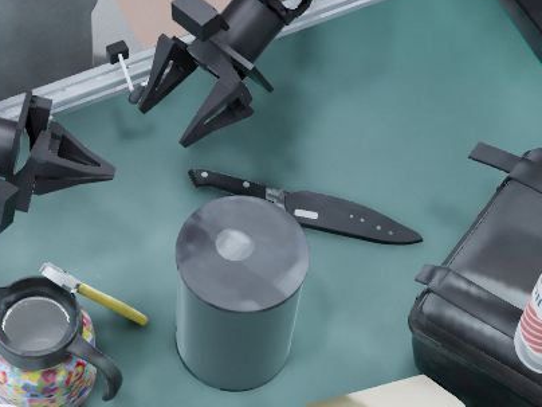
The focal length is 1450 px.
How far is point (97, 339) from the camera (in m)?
1.564
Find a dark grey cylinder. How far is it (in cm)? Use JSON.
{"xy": [254, 341], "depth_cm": 143.0}
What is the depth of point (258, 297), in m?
1.379
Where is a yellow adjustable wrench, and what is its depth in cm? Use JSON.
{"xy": [110, 302], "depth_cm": 149.8}
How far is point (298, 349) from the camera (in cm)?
155.2
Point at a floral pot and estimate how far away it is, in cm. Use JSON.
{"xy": [22, 344], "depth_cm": 154.8}
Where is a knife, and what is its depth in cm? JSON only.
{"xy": [384, 231], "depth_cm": 162.4}
